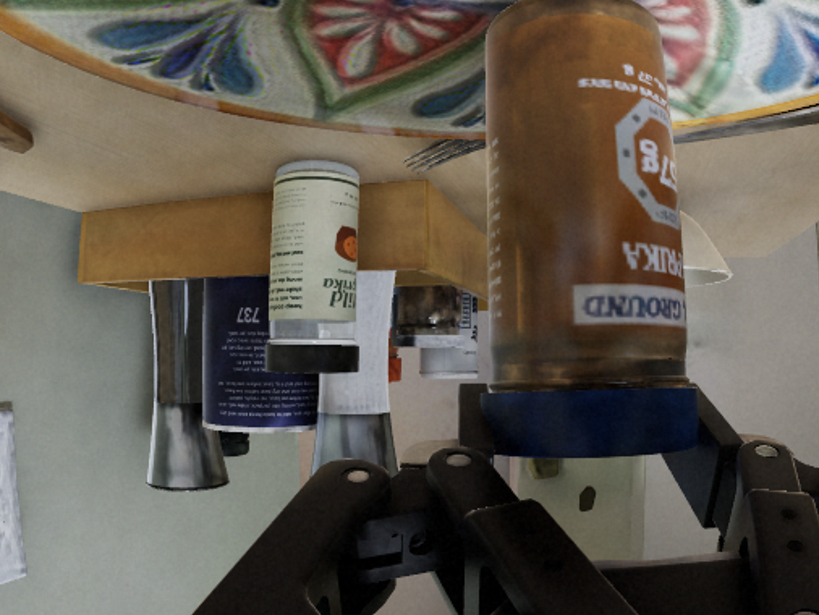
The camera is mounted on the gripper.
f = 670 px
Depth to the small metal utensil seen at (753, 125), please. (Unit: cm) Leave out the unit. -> 25.4
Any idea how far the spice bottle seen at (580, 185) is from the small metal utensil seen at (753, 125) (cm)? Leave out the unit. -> 15.7
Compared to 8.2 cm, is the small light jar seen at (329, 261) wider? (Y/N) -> N
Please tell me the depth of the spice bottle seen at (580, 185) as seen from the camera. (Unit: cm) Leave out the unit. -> 13.7
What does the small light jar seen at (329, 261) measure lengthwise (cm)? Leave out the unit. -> 9.3
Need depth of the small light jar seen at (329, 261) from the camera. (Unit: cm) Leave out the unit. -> 33.0
